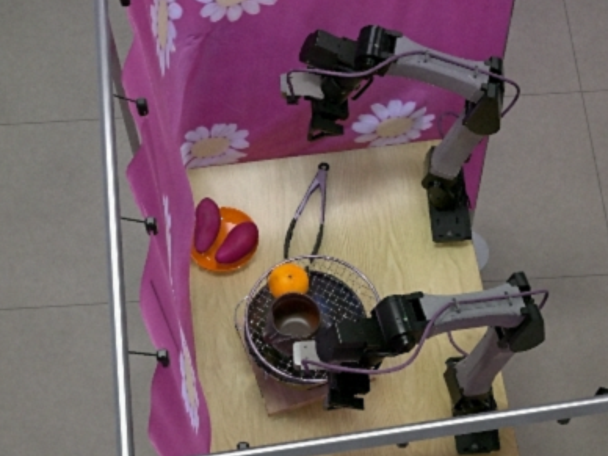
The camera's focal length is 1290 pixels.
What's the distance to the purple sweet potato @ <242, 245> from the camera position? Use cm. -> The depth of the purple sweet potato @ <242, 245> is 265 centimeters.
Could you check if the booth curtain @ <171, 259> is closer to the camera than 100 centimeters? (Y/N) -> N.
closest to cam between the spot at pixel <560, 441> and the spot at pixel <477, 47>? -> Between the spot at pixel <477, 47> and the spot at pixel <560, 441>, the nearer to the camera turns out to be the spot at pixel <477, 47>.
